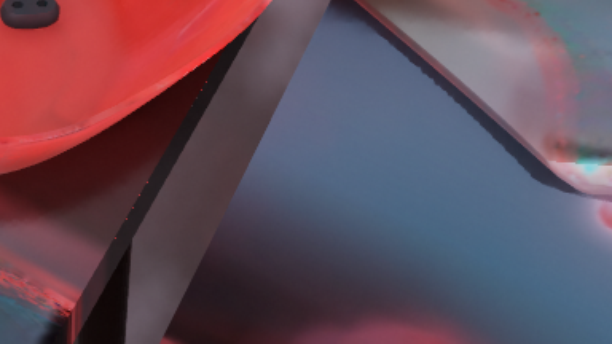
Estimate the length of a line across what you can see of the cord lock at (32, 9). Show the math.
Real span ≈ 2.2 cm
Endpoints: (0, 9), (60, 9)
Span in the image = 60 - 0 = 60 px
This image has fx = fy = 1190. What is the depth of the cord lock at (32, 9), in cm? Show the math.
Depth = focal length * real span / span in the image = 1190 * 2.2 / 60 = 43.6 cm
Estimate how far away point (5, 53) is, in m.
0.432
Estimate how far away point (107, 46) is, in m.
0.440
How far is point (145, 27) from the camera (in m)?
0.434
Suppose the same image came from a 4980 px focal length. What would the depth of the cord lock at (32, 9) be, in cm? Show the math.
Depth = focal length * real span / span in the image = 4980 * 2.2 / 60 = 182.6 cm
